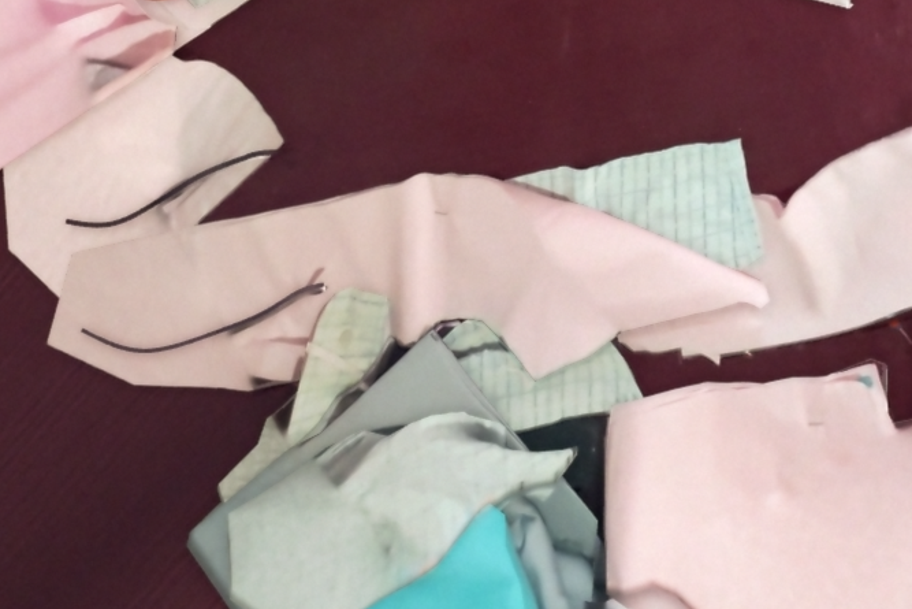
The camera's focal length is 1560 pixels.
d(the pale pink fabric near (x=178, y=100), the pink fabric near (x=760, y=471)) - 0.61 m
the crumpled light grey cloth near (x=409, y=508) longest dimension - 0.26 m
